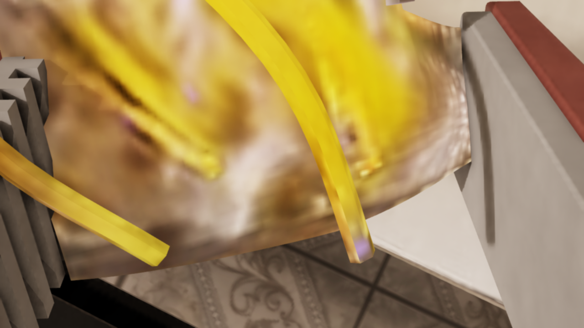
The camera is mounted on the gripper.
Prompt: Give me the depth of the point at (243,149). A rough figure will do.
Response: Approx. 6 centimetres.

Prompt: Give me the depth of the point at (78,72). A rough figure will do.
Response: Approx. 6 centimetres.

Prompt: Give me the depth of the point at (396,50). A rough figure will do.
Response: Approx. 7 centimetres.

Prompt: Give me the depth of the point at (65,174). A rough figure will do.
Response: Approx. 6 centimetres.

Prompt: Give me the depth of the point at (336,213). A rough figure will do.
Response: Approx. 5 centimetres.

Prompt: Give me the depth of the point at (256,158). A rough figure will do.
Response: Approx. 7 centimetres.

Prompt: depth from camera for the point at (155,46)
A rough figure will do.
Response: Approx. 6 centimetres.

